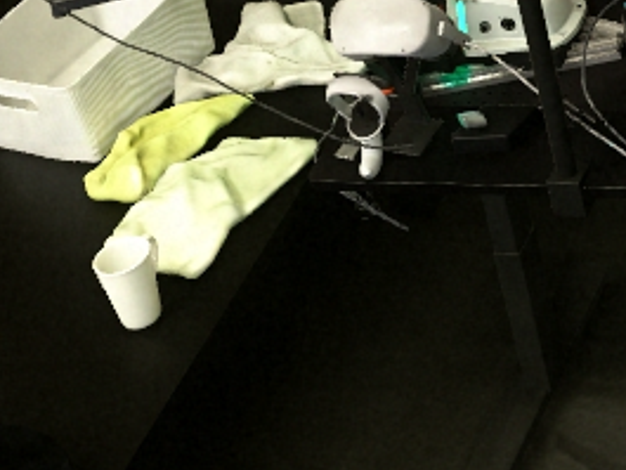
So how far is the vr headset at pixel x=376, y=12 from the yellow cloth at pixel x=173, y=133?
0.51m.

How far apart, point to point, are the surface at x=572, y=232 and the surface at x=152, y=423?
1.44m.

Compare the depth of the vr headset at pixel x=376, y=12 and the surface at x=270, y=36. Which is farther?
The surface at x=270, y=36.

closest to cam between the yellow cloth at pixel x=173, y=133 and the surface at x=152, y=423?
The surface at x=152, y=423.

What depth does the camera see the pale crumpled cloth at pixel x=187, y=249 at?
2.60m.

In three-dimensional space, how far apart are the surface at x=270, y=36 and the pale crumpled cloth at pixel x=187, y=249?
0.58m.

What is the distance between the camera and the surface at x=572, y=232?
3.54m.

Quick one: depth of the surface at x=360, y=105?
2.58m.

